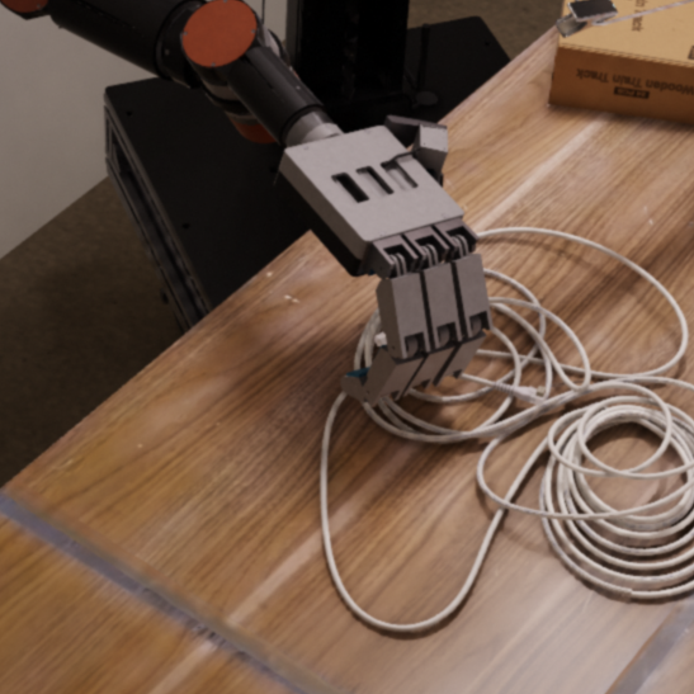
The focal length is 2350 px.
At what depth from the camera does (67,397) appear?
10.103 ft

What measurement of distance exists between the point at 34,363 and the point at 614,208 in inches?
49.03

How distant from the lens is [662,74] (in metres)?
2.13

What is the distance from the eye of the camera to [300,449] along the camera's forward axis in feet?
6.04

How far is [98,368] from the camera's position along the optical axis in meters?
3.12

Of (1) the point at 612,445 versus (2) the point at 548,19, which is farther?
(2) the point at 548,19

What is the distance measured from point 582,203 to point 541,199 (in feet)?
0.12

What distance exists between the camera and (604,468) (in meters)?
1.79

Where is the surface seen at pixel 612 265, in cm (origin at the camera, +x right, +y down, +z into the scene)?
(22.8, -7.0, 201.5)

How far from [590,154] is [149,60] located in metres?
0.42

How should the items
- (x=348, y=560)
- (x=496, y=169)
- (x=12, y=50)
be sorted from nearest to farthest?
(x=348, y=560)
(x=496, y=169)
(x=12, y=50)

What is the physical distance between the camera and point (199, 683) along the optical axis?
1.67m

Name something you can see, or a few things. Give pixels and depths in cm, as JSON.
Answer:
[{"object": "white cable", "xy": [325, 505], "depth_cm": 179.2}]

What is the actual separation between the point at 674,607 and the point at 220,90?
0.57 m

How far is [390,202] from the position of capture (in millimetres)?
1798

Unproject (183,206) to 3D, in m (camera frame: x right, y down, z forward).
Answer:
(-0.194, -0.167, 2.790)

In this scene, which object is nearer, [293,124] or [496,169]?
[293,124]

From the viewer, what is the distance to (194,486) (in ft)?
5.93
